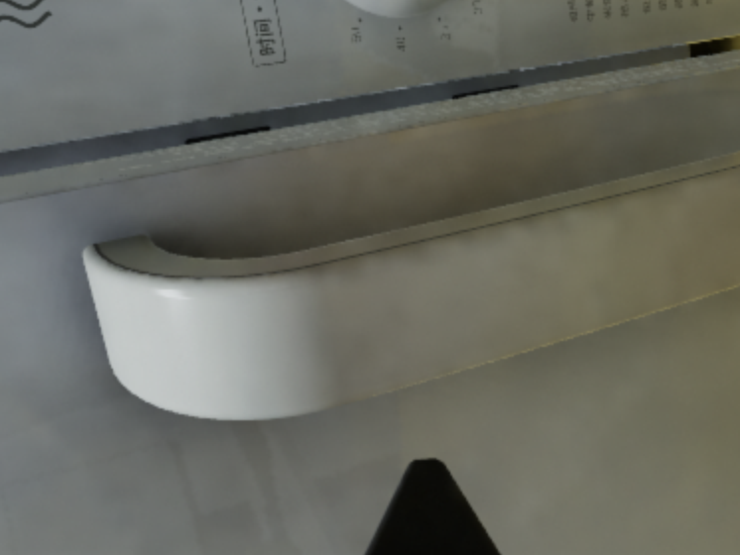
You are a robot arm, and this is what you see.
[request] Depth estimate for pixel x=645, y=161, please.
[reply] 169 mm
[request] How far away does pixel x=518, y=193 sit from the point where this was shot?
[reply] 159 mm
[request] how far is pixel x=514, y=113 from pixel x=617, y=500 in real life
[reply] 102 mm
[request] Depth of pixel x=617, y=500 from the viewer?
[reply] 196 mm
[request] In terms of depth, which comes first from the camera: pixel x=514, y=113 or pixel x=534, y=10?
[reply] pixel x=514, y=113
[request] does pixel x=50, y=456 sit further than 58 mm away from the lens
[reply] yes
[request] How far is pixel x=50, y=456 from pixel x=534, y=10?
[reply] 157 mm
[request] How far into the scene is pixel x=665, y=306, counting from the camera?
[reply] 133 mm
